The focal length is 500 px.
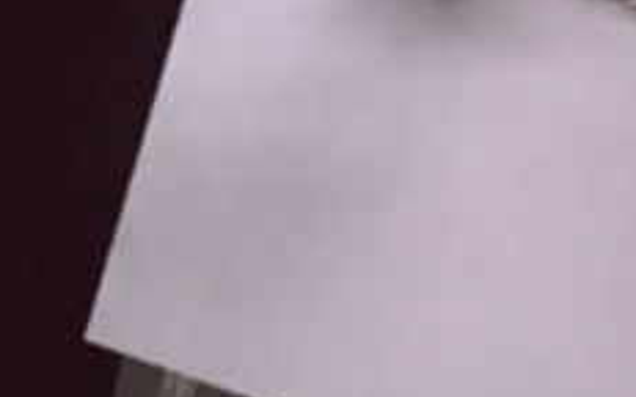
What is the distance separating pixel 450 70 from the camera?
237 mm

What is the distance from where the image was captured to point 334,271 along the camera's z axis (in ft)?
0.854

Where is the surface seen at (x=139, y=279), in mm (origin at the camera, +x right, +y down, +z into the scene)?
(-109, 46, 360)

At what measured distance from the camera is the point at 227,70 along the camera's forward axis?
353mm

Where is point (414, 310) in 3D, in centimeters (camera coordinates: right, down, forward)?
(4.4, 4.6, 22.8)

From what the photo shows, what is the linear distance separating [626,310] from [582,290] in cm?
1.6

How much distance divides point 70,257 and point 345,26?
112.9 cm

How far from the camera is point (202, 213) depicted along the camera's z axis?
1.099ft

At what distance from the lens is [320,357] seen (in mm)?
256

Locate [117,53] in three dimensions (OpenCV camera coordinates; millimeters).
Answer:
(-495, -378, 1328)

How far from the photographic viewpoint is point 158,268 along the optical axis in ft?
1.149

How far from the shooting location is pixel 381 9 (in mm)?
274

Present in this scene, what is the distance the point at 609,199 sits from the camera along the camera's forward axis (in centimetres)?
18.1

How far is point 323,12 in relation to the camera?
30.4 cm
